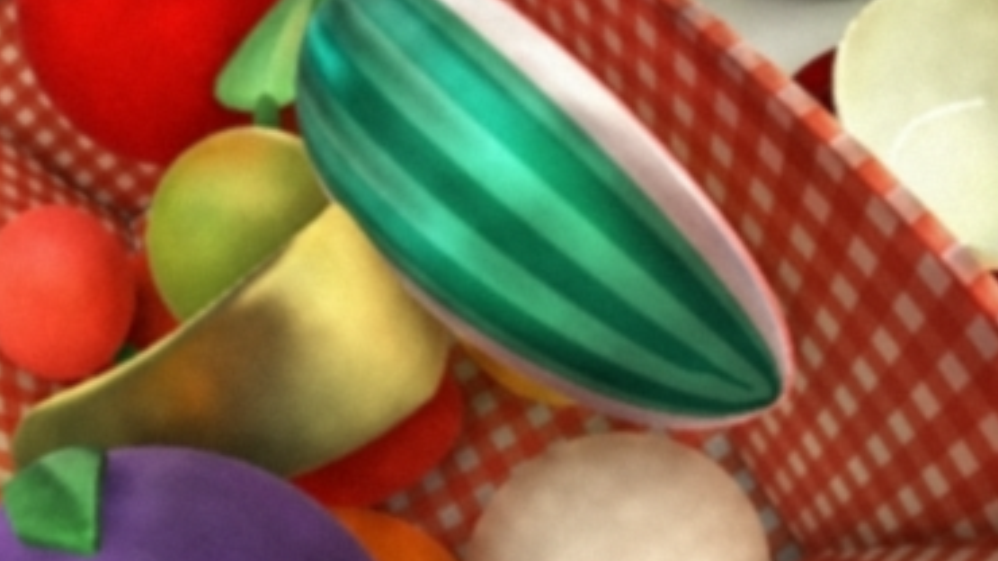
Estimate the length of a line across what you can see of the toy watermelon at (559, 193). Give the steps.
Real size ≈ 3.9 cm
Opposite edges: (437, 316), (636, 117)
Size in the image = sqrt((636 - 437)^2 + (316 - 117)^2) = 281 px
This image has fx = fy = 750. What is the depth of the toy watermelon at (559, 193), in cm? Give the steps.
Depth = focal length * real size / size in the image = 750 * 3.9 / 281 = 10.4 cm
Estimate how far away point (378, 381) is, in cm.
10.8
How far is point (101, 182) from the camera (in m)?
0.257
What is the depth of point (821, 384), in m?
0.117
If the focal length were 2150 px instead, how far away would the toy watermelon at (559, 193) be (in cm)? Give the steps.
Depth = focal length * real size / size in the image = 2150 * 3.9 / 281 = 29.8 cm
